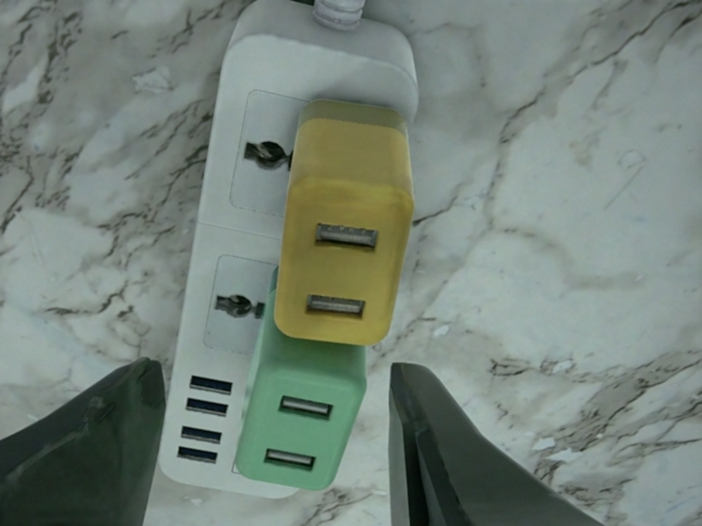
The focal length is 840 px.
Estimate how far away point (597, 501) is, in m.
0.330
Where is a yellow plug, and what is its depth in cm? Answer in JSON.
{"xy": [369, 192], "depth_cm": 16.8}
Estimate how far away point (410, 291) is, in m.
0.275
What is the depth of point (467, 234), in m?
0.263
